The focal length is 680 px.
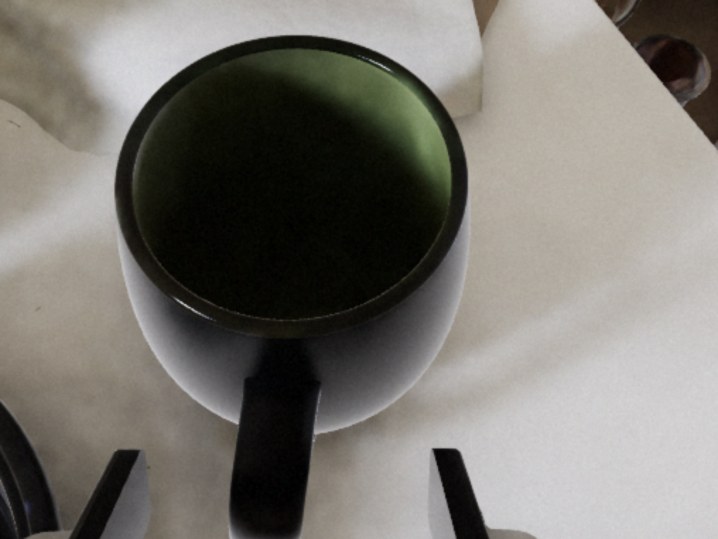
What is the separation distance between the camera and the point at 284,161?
0.816 ft

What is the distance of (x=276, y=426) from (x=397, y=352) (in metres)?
0.04

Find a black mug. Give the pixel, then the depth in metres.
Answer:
[342, 228], 0.266 metres

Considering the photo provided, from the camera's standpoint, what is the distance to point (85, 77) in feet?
0.99

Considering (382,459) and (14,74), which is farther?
(14,74)

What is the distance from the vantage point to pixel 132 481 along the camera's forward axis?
156 mm

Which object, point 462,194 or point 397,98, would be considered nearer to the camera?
point 462,194

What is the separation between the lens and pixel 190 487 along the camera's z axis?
0.785 ft

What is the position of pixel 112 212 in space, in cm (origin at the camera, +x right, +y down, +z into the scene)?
(-10.6, -2.4, 28.5)

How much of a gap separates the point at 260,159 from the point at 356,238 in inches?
1.94

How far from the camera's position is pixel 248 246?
261mm

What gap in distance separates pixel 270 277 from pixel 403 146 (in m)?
0.08

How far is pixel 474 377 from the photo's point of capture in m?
0.26

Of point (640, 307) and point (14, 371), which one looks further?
point (640, 307)

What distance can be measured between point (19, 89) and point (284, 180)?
148 millimetres

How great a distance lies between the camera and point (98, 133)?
299 millimetres

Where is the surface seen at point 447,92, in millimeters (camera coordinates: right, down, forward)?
(39, -78, 300)

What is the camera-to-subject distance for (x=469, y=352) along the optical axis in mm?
266
